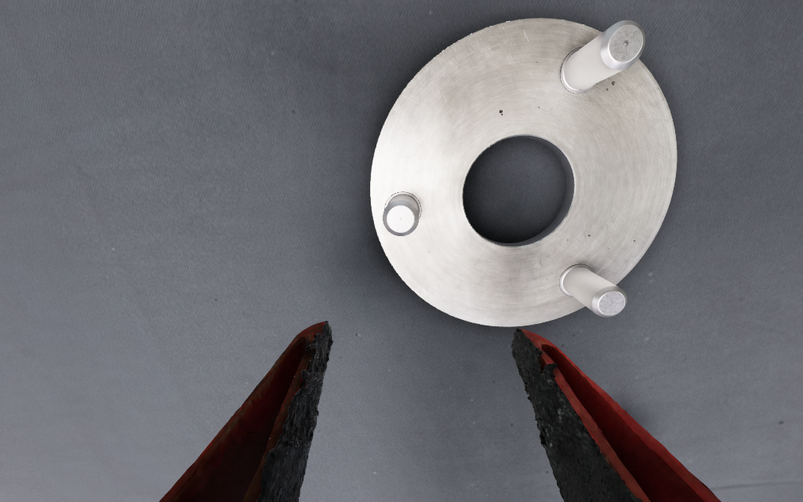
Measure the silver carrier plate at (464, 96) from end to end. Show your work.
Actual size ≈ 13.7 cm
Edges: (523, 18), (523, 326)
Size in the image = 326 - 18 = 308 px
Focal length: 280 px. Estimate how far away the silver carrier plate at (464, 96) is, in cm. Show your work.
Distance = focal length · actual size / size in the image = 280 · 13.7 / 308 = 12.5 cm
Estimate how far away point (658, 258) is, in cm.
14.5
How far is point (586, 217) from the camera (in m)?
0.133
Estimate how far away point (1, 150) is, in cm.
14.3
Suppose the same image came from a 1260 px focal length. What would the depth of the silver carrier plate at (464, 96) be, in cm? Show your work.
Distance = focal length · actual size / size in the image = 1260 · 13.7 / 308 = 56.0 cm
